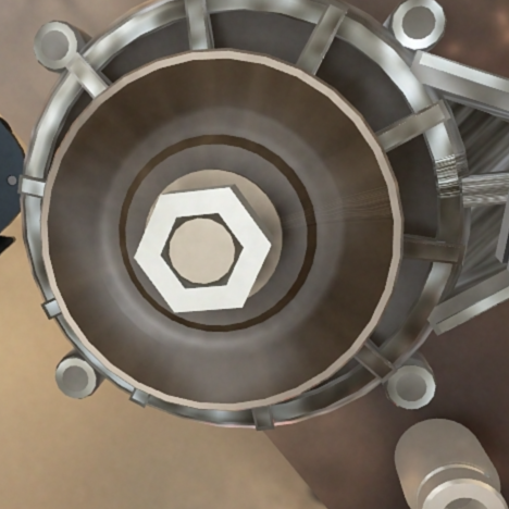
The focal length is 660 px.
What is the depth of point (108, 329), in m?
0.14
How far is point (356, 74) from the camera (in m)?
0.17
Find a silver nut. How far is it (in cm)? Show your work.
Location: (166, 219)
Opposite edges: (177, 311), (230, 183)
Apparent size = √((230 − 177)² + (311 − 183)²) = 139 px
Physical size ≈ 2.5 cm
Distance from the camera = focal length × physical size ÷ apparent size = 660 × 2.5 ÷ 139 = 11.9 cm
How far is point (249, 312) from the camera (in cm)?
13.9
